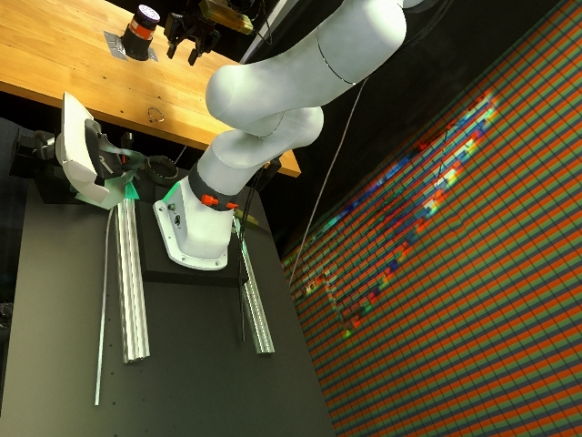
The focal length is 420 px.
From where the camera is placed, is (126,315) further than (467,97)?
No

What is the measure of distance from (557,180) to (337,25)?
83.6 centimetres

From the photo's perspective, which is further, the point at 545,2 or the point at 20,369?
the point at 545,2

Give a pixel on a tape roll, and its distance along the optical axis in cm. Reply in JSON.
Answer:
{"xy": [147, 166], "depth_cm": 105.3}

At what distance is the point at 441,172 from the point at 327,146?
450mm

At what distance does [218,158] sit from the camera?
83.7 centimetres

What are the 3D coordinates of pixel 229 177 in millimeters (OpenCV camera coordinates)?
(-125, -84, 854)

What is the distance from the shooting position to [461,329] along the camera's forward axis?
1244mm

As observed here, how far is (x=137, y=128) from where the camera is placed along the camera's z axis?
1.15 metres

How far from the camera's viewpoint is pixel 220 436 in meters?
0.77

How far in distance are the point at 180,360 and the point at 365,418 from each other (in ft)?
2.88

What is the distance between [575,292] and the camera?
1.05 m

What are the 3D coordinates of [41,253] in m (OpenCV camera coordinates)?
(-0.460, 0.065, 0.771)

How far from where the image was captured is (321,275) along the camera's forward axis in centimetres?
170.5

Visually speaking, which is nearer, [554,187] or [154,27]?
[554,187]

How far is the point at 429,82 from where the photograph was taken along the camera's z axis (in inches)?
53.15

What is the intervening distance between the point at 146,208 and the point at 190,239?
5.70 inches

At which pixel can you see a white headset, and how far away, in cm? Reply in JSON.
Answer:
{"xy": [78, 152], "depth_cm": 74.0}

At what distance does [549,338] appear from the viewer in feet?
3.52
